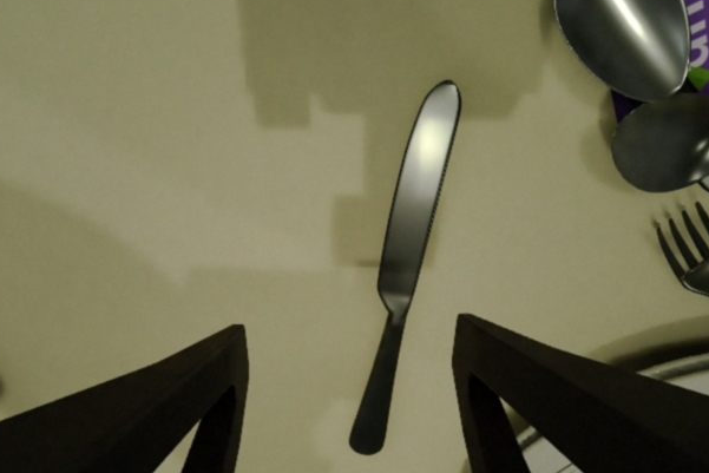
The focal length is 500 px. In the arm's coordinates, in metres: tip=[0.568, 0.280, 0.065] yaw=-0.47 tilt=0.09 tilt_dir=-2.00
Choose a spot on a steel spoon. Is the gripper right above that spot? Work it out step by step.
Steel spoon: at (647, 12)
Where the gripper would land: (345, 167)
Offset right in the picture: about 0.105 m
Offset up in the picture: about 0.058 m
Picture right, in the arm's axes = (cos(yaw), sin(yaw)) = (cos(-0.47), sin(-0.47)) = (0.892, -0.453)
Picture up, in the arm's axes = (-sin(yaw), cos(yaw)) = (0.453, 0.892)
Move = offset right * picture right + offset up * picture up = 0.105 * (0.892, -0.453) + 0.058 * (0.453, 0.892) = (0.120, 0.004) m
Goal = tip + move = (0.568, 0.280) + (0.120, 0.004) = (0.688, 0.284) m
Length of the move = sqrt(0.120^2 + 0.004^2) = 0.120 m
Lined up (within 0.02 m)? 0.120 >= 0.02, so no
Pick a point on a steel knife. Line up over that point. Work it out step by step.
Steel knife: at (396, 278)
Where the gripper would land: (345, 167)
Offset right in the picture: about 0.024 m
Offset up in the picture: about -0.055 m
Picture right, in the arm's axes = (cos(yaw), sin(yaw)) = (cos(-0.47), sin(-0.47)) = (0.892, -0.453)
Picture up, in the arm's axes = (-sin(yaw), cos(yaw)) = (0.453, 0.892)
Move = offset right * picture right + offset up * picture up = 0.024 * (0.892, -0.453) + (-0.055) * (0.453, 0.892) = (-0.004, -0.060) m
Goal = tip + move = (0.568, 0.280) + (-0.004, -0.060) = (0.564, 0.220) m
Length of the move = sqrt((-0.004)^2 + (-0.060)^2) = 0.060 m
Lined up before moving (within 0.02 m)? 0.060 >= 0.02, so no
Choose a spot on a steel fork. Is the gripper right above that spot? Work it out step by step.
Steel fork: at (698, 283)
Where the gripper would land: (345, 167)
Offset right in the picture: about 0.171 m
Offset up in the picture: about -0.058 m
Picture right, in the arm's axes = (cos(yaw), sin(yaw)) = (cos(-0.47), sin(-0.47)) = (0.892, -0.453)
Picture up, in the arm's axes = (-sin(yaw), cos(yaw)) = (0.453, 0.892)
Move = offset right * picture right + offset up * picture up = 0.171 * (0.892, -0.453) + (-0.058) * (0.453, 0.892) = (0.126, -0.129) m
Goal = tip + move = (0.568, 0.280) + (0.126, -0.129) = (0.694, 0.151) m
Length of the move = sqrt(0.126^2 + (-0.129)^2) = 0.180 m
Lined up (within 0.02 m)? 0.180 >= 0.02, so no
